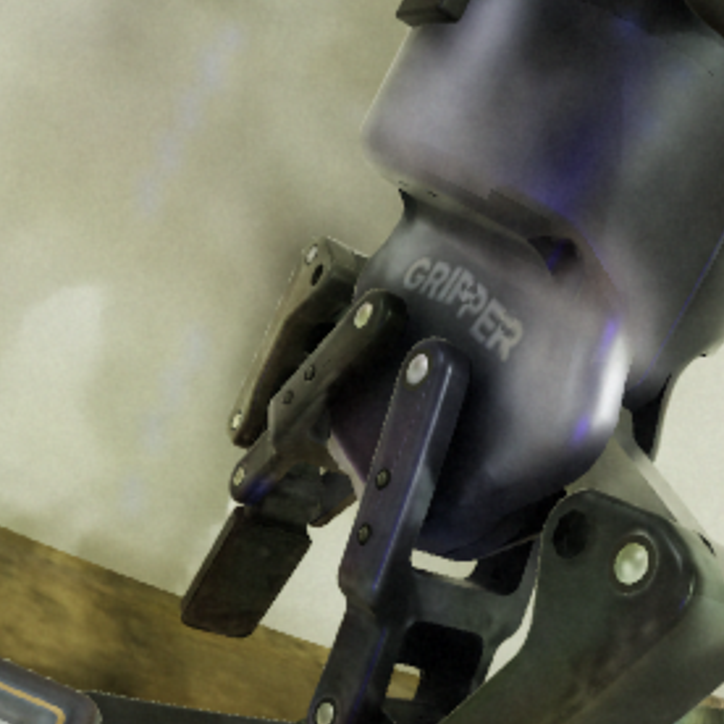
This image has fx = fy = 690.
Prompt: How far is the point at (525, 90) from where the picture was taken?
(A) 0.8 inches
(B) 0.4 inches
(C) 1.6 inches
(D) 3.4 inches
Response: (D)

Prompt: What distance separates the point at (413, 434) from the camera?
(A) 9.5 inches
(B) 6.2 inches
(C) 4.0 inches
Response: (C)

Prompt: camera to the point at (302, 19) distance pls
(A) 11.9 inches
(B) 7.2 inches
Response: (B)

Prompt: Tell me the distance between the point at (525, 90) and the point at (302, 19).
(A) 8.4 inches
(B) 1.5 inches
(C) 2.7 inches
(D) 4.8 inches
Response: (D)

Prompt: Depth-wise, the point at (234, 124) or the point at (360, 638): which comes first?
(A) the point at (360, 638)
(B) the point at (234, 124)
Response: (A)

